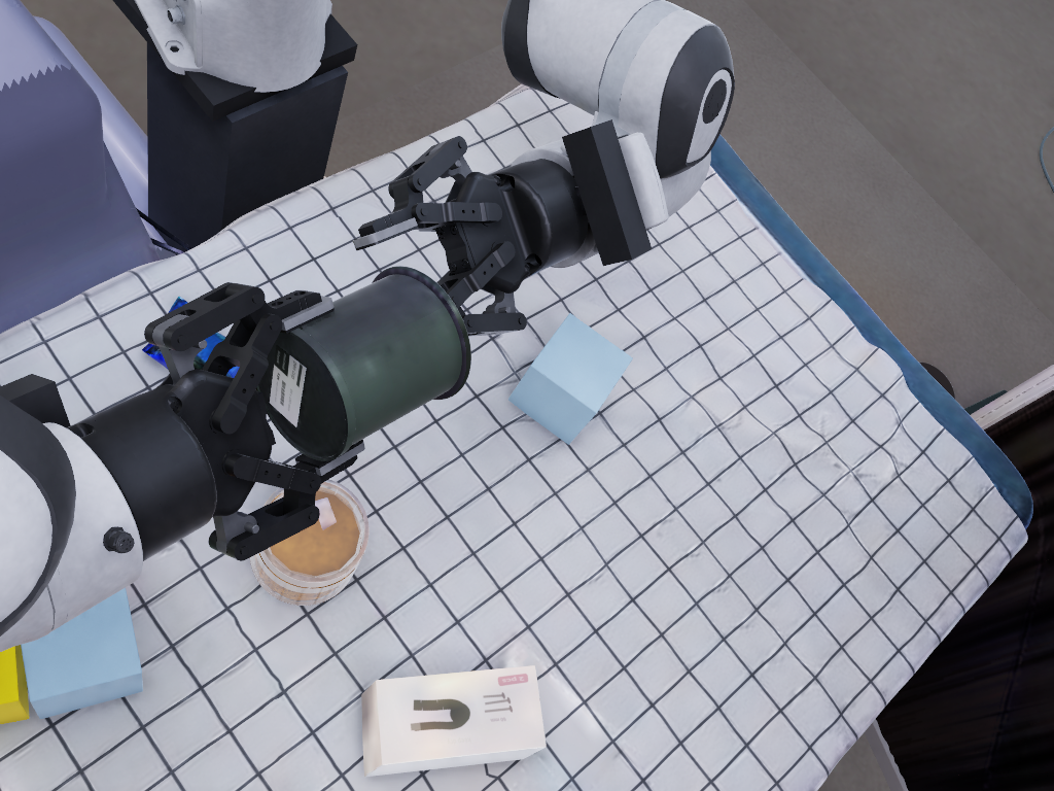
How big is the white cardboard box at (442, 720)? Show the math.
True size ≈ 13.4 cm
Endpoints: (362, 729), (541, 709)
Apparent size = √((541 - 362)² + (729 - 709)²) = 180 px
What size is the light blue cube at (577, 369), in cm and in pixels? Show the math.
True size ≈ 9.8 cm
Endpoints: (539, 423), (601, 335)
Apparent size = √((601 - 539)² + (423 - 335)²) = 108 px
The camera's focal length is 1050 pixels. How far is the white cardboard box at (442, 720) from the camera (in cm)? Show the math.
Depth = focal length × true size / apparent size = 1050 × 13.4 / 180 = 78.2 cm
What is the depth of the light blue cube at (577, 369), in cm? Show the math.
Depth = focal length × true size / apparent size = 1050 × 9.8 / 108 = 95.3 cm
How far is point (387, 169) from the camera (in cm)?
103.6
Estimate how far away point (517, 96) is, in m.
1.13
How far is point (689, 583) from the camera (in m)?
0.94
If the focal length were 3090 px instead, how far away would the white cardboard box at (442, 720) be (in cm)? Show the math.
Depth = focal length × true size / apparent size = 3090 × 13.4 / 180 = 230.0 cm
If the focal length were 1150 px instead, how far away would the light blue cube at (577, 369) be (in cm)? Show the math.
Depth = focal length × true size / apparent size = 1150 × 9.8 / 108 = 104.4 cm
